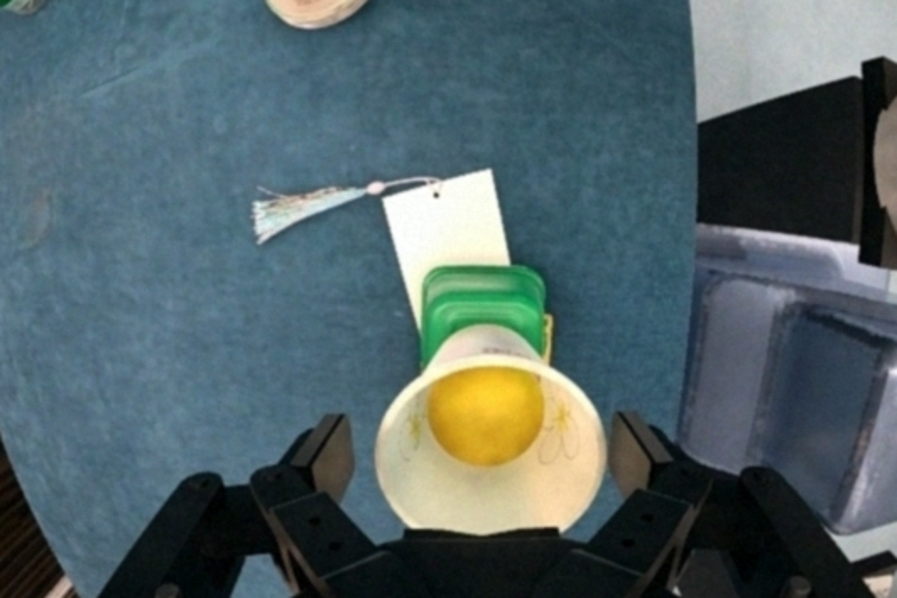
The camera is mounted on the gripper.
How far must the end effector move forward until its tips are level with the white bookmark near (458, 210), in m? 0.148 m.
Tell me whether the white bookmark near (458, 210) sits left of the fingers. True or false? True.
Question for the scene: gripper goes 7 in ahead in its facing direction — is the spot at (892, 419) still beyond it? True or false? False.
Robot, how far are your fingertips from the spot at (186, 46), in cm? 33.0 cm.
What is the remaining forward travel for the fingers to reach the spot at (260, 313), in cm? 14.9 cm.
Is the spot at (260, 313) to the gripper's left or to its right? Left.
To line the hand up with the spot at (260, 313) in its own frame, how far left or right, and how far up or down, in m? Left: 0.149 m, up: 0.014 m.
